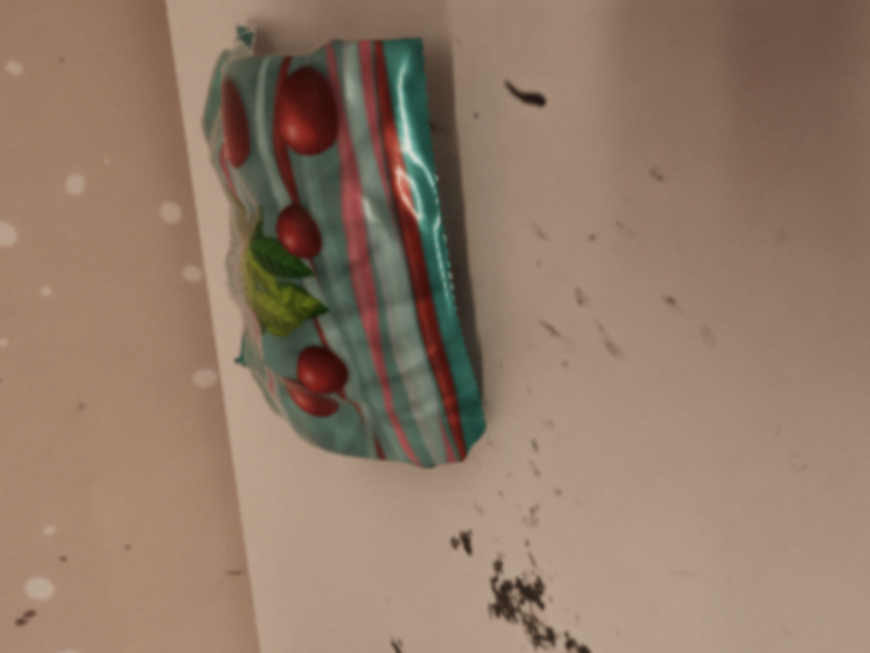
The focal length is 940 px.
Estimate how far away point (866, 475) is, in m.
0.19
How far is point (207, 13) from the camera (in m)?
0.36
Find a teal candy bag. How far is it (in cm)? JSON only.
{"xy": [278, 149], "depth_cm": 24.5}
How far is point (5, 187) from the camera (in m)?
0.39
